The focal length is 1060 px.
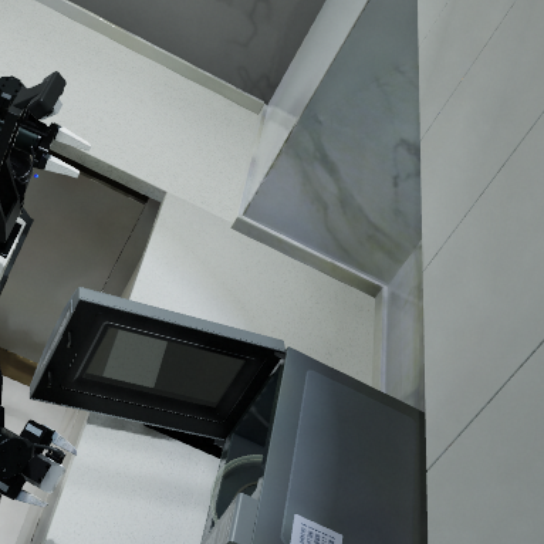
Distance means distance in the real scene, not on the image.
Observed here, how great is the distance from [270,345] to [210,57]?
1419 millimetres

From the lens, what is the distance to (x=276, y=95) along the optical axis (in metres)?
3.042

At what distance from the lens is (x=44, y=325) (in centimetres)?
292.9

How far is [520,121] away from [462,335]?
1.030 feet

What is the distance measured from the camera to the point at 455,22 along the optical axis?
1890 millimetres

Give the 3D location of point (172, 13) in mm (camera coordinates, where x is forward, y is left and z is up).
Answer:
(3008, 277, 717)

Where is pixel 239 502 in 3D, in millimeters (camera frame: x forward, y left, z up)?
(1559, 49, -343)

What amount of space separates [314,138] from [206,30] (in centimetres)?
71.3

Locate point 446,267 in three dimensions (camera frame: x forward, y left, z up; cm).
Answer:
(136.2, -22.4, 0.5)

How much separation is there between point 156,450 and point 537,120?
99.5 centimetres

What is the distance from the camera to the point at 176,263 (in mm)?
2422

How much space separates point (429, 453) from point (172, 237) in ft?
4.693

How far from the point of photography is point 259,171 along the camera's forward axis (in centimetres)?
269.2

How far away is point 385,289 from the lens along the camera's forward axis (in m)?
2.684

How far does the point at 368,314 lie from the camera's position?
263.8 centimetres

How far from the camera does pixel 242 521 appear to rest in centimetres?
153.1

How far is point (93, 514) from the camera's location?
178.2 centimetres
